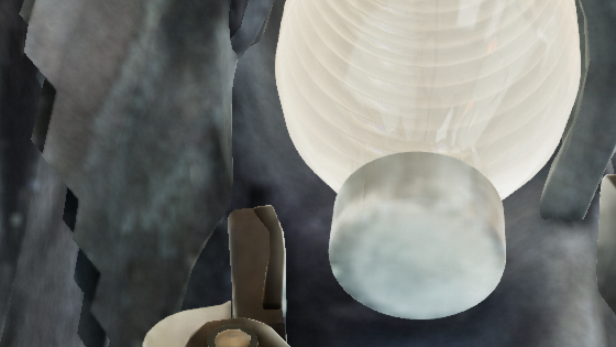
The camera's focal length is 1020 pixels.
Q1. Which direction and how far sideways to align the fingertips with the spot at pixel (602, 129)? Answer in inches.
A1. The left/right displacement of the spot at pixel (602, 129) relative to the tool tip is 1.5 inches to the right.

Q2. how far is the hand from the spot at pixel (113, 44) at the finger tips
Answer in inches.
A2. The distance from the fingertips to the spot at pixel (113, 44) is 2.5 inches.

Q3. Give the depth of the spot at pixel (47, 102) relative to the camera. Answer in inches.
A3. Seen from the camera, the spot at pixel (47, 102) lies at a depth of 6.4 inches.

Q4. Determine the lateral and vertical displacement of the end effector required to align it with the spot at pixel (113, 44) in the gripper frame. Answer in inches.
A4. To line the gripper up with the spot at pixel (113, 44) in its own frame, it should move 2.1 inches to the left and 1.2 inches up.

